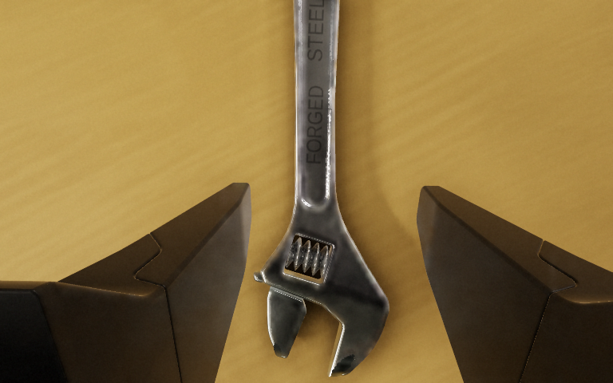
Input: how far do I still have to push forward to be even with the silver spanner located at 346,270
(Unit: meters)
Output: 0.015 meters
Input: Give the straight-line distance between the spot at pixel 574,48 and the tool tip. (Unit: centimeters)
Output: 10.8 centimeters
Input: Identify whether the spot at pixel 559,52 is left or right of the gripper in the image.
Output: right
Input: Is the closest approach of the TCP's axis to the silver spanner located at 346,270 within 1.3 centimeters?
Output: nope
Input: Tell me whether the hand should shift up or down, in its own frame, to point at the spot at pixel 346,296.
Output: down
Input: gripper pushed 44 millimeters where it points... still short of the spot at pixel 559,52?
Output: yep
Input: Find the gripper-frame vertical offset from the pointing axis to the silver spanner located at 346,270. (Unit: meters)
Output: 0.032 meters down
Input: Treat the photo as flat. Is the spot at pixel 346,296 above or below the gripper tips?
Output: below
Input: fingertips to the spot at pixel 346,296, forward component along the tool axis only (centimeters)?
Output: 1.0 centimeters
